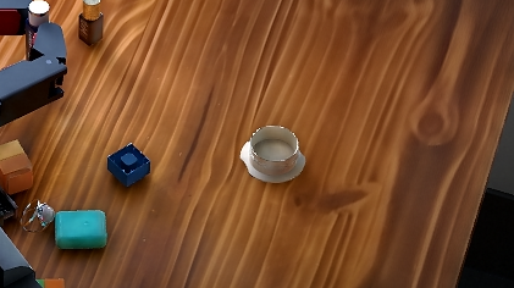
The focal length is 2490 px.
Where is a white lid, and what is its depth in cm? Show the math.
Pixel: (277, 162)
Edge pixels: (259, 129), (285, 181)
Apparent size = √((285 − 259)² + (181 − 129)²) = 58 px
Real size ≈ 6.3 cm
Depth = focal length × real size / apparent size = 2490 × 6.3 / 58 = 270.5 cm
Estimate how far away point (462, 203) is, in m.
2.555
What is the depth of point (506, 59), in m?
2.695
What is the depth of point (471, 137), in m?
2.617
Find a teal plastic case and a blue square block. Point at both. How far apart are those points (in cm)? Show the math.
Teal plastic case: at (72, 233), depth ≈ 249.3 cm
Blue square block: at (134, 169), depth ≈ 255.9 cm
Difference across the image ≈ 8.9 cm
Depth difference = 255.9 − 249.3 = 6.6 cm
Distance = √(difference across the image² + depth difference²) = √(8.9² + 6.6²) = 11.1 cm
